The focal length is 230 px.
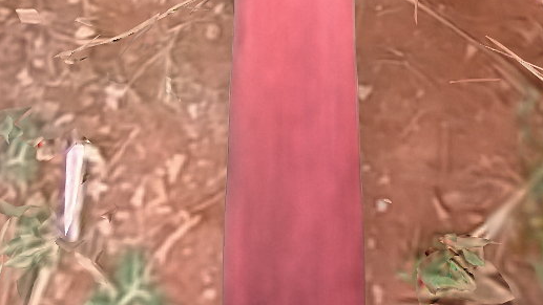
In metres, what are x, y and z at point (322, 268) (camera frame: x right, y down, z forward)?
(0.015, 0.031, 0.061)

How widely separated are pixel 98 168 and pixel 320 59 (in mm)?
163

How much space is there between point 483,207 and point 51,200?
267mm

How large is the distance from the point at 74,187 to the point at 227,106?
0.105 meters

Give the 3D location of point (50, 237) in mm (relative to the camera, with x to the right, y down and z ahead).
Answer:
(-128, 51, 160)

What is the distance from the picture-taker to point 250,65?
0.075m

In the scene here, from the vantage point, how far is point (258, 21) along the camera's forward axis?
2.94 inches

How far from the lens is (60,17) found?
19.6cm

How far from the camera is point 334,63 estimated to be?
70 millimetres

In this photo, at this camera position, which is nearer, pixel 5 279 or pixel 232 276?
pixel 232 276

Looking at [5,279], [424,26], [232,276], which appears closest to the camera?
[232,276]

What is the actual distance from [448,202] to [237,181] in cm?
13.0

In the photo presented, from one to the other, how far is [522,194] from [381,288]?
0.328 feet

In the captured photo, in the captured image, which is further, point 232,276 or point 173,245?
point 173,245

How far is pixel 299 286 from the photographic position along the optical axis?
61 mm

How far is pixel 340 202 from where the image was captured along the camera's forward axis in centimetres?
6.5

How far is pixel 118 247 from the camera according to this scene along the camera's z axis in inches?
6.19

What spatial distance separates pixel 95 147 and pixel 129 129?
24 millimetres

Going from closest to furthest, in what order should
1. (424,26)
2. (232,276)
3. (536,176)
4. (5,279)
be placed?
1. (232,276)
2. (536,176)
3. (424,26)
4. (5,279)

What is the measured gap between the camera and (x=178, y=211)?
0.501 feet

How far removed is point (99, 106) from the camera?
0.594 feet

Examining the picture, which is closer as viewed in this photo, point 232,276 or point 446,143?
point 232,276

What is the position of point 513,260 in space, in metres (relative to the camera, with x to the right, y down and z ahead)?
(0.139, 0.062, 0.115)
